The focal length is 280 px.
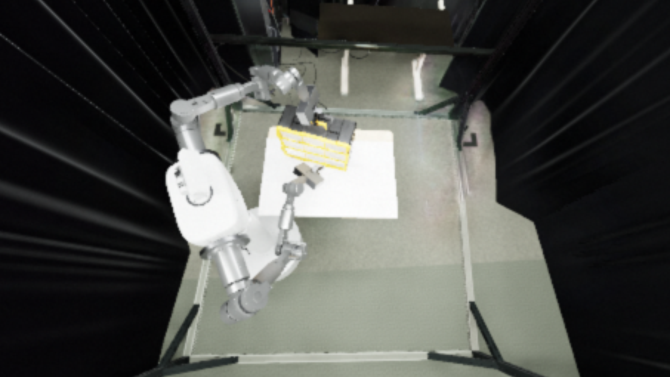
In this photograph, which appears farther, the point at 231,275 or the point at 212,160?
the point at 212,160

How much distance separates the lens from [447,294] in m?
2.058

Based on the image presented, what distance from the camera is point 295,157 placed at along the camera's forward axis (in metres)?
1.696

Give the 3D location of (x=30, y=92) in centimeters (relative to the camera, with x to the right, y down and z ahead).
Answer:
(-125.7, -39.8, 120.4)

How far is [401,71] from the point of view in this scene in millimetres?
2802

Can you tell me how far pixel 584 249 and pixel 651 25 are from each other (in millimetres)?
1305

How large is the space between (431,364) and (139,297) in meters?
1.922

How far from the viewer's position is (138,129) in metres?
1.841

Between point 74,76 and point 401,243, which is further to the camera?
point 401,243

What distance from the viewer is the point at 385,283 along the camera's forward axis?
82.04 inches

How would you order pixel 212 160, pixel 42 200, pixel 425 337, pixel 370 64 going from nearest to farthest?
1. pixel 212 160
2. pixel 42 200
3. pixel 425 337
4. pixel 370 64

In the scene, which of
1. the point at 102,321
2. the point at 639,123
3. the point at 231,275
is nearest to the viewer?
the point at 231,275

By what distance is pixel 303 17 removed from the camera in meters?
2.523

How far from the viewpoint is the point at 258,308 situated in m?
0.905

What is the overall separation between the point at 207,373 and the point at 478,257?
2105 millimetres

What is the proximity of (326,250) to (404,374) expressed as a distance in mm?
997

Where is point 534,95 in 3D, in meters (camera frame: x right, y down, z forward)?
(1.528, -0.709, 2.070)

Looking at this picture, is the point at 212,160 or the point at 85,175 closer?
the point at 212,160

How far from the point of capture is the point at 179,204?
0.977 m

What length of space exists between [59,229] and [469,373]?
95.86 inches

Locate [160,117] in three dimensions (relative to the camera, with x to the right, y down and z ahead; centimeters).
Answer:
(-126.4, -51.7, 208.3)

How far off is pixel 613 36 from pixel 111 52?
108.58 inches

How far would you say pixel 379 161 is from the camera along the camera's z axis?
1718 millimetres
